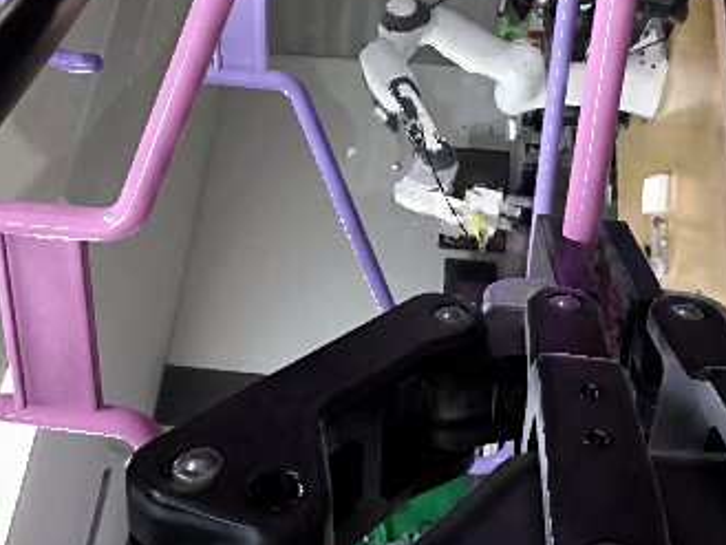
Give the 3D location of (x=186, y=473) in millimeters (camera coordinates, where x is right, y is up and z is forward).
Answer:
(-19, -22, 92)

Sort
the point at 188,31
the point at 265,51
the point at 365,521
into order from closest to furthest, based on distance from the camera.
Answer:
the point at 365,521 → the point at 188,31 → the point at 265,51

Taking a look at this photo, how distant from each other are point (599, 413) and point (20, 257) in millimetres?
126

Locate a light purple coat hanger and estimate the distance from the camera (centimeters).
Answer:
(248, 43), 27.8 centimeters

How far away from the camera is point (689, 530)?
0.09 metres

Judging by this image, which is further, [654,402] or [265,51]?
[265,51]

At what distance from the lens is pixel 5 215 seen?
16.5cm

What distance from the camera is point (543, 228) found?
159 mm

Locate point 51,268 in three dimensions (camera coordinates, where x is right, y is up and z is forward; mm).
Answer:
(-65, 1, 171)

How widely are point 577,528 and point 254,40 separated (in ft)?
0.76

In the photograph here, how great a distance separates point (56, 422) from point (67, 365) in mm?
15

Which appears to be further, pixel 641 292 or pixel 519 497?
pixel 641 292

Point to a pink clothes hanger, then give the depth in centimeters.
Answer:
(29, 298), 17.5 centimeters

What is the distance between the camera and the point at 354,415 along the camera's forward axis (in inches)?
4.23

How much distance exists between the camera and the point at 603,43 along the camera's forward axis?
0.448 feet

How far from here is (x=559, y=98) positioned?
0.902ft

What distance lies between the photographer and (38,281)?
173 mm

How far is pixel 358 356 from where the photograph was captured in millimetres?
113
